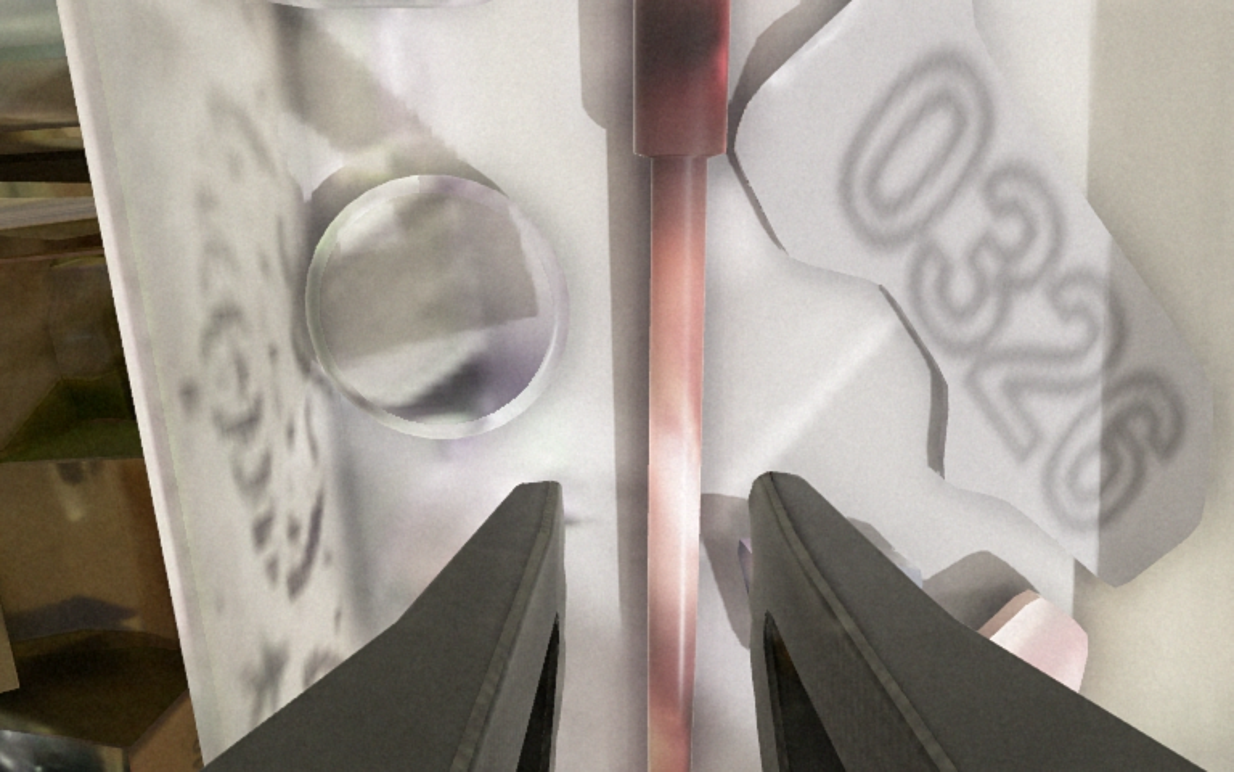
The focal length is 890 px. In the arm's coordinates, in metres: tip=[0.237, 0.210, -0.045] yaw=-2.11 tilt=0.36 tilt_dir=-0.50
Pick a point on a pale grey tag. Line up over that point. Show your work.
Pale grey tag: at (1090, 422)
Spot straight below the gripper: (650, 430)
Gap right in the picture ~ 0.068 m
Gap up in the picture ~ 0.001 m
Picture right, in the arm's axes = (cos(yaw), sin(yaw)) = (cos(-2.11), sin(-2.11)) = (-0.513, -0.858)
Picture up, in the arm's axes = (-sin(yaw), cos(yaw)) = (0.858, -0.513)
Move = gap right * picture right + gap up * picture up = 0.068 * (-0.513, -0.858) + 0.001 * (0.858, -0.513) = (-0.034, -0.059) m
Target = tip + move = (0.237, 0.210) + (-0.034, -0.059) = (0.203, 0.151) m
Length of the move = sqrt((-0.034)**2 + (-0.059)**2) = 0.068 m
Already lined up (within 0.02 m)? 0.068 >= 0.02, so no
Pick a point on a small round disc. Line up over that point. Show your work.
Small round disc: at (421, 327)
Spot straight below the gripper: (650, 430)
Gap right in the picture ~ -0.034 m
Gap up in the picture ~ 0.016 m
Picture right, in the arm's axes = (cos(yaw), sin(yaw)) = (cos(-2.11), sin(-2.11)) = (-0.513, -0.858)
Picture up, in the arm's axes = (-sin(yaw), cos(yaw)) = (0.858, -0.513)
Move = gap right * picture right + gap up * picture up = -0.034 * (-0.513, -0.858) + 0.016 * (0.858, -0.513) = (0.031, 0.021) m
Target = tip + move = (0.237, 0.210) + (0.031, 0.021) = (0.268, 0.231) m
Length of the move = sqrt(0.031**2 + 0.021**2) = 0.037 m
Already lined up (within 0.02 m)? 0.037 >= 0.02, so no
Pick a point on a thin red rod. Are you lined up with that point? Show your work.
Thin red rod: at (662, 55)
Spot straight below the gripper: (650, 430)
Gap right in the picture ~ 0.001 m
Gap up in the picture ~ 0.053 m
Picture right, in the arm's axes = (cos(yaw), sin(yaw)) = (cos(-2.11), sin(-2.11)) = (-0.513, -0.858)
Picture up, in the arm's axes = (-sin(yaw), cos(yaw)) = (0.858, -0.513)
Move = gap right * picture right + gap up * picture up = 0.001 * (-0.513, -0.858) + 0.053 * (0.858, -0.513) = (0.045, -0.028) m
Target = tip + move = (0.237, 0.210) + (0.045, -0.028) = (0.282, 0.182) m
Length of the move = sqrt(0.045**2 + (-0.028)**2) = 0.053 m
Lined up (within 0.02 m)? 0.053 >= 0.02, so no
